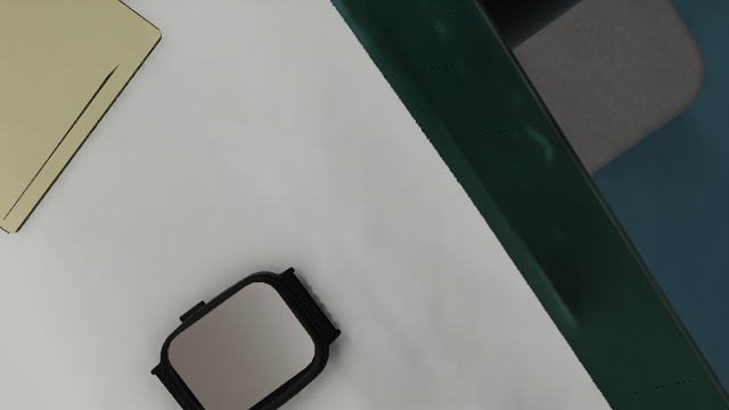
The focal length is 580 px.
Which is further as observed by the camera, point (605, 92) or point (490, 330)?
point (605, 92)

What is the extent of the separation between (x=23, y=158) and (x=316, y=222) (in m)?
0.10

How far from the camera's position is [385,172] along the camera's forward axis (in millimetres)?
203

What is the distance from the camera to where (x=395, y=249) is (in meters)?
0.20

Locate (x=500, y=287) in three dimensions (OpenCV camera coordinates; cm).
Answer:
(4.9, 3.0, 20.7)

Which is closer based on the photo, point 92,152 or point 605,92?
point 92,152

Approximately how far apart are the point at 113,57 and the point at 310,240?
0.298ft

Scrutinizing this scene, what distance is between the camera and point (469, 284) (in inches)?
8.11

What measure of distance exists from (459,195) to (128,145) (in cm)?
11.6

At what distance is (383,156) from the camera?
0.20 meters

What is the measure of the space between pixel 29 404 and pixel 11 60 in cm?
11.7

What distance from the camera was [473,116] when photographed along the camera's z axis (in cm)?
20.5

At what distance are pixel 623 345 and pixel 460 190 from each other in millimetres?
84

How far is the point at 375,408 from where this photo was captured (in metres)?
0.21

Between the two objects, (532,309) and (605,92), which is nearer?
(532,309)

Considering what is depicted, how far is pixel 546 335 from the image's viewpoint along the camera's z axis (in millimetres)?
209

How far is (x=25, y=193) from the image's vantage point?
19.4cm

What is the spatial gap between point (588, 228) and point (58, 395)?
0.642 feet

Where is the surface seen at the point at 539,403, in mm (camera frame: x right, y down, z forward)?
(64, 72, 209)

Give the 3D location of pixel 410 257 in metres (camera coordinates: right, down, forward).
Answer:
(0.016, 0.019, 0.204)

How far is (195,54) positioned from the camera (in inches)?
7.74
